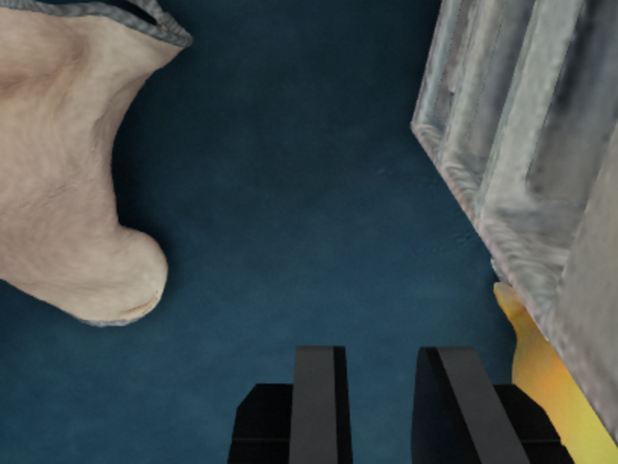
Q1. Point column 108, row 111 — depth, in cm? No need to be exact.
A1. 31 centimeters

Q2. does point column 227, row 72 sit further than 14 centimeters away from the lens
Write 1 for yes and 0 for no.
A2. 1

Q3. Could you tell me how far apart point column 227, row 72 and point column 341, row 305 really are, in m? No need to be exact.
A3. 0.16 meters

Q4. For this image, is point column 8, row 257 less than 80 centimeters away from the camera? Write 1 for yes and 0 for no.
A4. 1

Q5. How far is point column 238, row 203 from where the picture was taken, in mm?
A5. 377 millimeters

